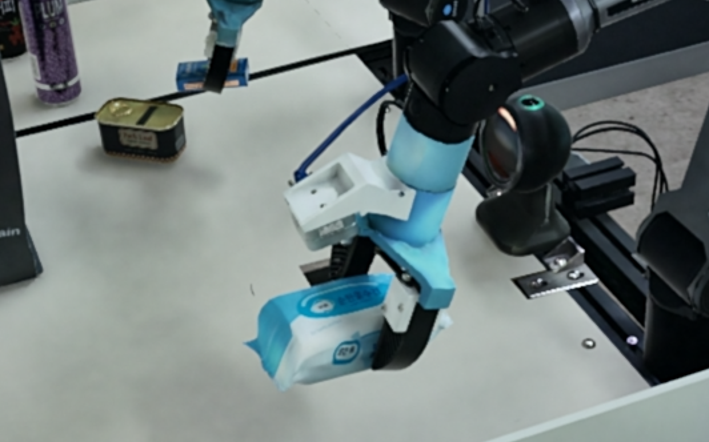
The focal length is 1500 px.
Question: I'd like to know the distance between the round black gadget near (529, 128) and the slim purple drink can near (63, 81). Measure in m. Return JSON.
Answer: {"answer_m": 0.63}

Question: Depth-wise, the round black gadget near (529, 128) or the slim purple drink can near (63, 81): which comes first? Return JSON.
Answer: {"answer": "round black gadget"}

Question: How far off is the meat can near (163, 133) from whoever took this picture (m)? Return JSON.
Answer: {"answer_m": 1.67}

Question: Distance of pixel (255, 333) from the lens (m)? Return JSON.
Answer: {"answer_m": 1.44}

Question: Depth estimate for pixel (503, 143), please. Measure in m. Return JSON.
Answer: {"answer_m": 1.49}

Question: How much greater is the camera distance to pixel (315, 417) than to pixel (403, 346) (m)? Return JSON.
Answer: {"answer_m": 0.19}

Question: depth of pixel (580, 238)
Measure in m. Return JSON.
Answer: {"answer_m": 1.57}

Question: Depth estimate for pixel (444, 374), please. Measure in m. Return JSON.
Answer: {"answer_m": 1.38}

